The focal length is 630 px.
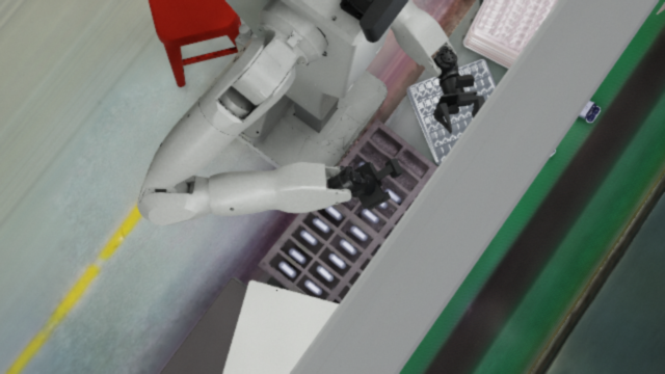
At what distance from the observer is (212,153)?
137.8 centimetres

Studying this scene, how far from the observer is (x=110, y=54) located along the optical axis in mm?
2683

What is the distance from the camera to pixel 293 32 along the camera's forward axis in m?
1.250

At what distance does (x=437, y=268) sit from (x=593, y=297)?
4.404 feet

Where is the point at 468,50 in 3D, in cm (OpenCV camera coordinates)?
(41.7, -42.0, 195.1)

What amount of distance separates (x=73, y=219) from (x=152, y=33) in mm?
846

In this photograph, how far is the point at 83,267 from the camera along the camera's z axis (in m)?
2.582

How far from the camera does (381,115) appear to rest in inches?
106.39

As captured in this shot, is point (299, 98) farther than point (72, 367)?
No

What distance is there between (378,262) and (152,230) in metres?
2.031

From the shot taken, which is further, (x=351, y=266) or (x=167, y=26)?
(x=167, y=26)

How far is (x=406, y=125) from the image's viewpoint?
6.290 feet

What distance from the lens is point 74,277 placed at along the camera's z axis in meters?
2.576

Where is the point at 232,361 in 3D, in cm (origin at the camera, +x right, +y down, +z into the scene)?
(-27.5, 47.7, 174.0)

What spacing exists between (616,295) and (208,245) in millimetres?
1540

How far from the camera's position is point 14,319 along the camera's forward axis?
2548 millimetres

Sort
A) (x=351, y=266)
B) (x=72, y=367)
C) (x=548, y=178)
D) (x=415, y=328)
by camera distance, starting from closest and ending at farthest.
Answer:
(x=415, y=328), (x=351, y=266), (x=548, y=178), (x=72, y=367)
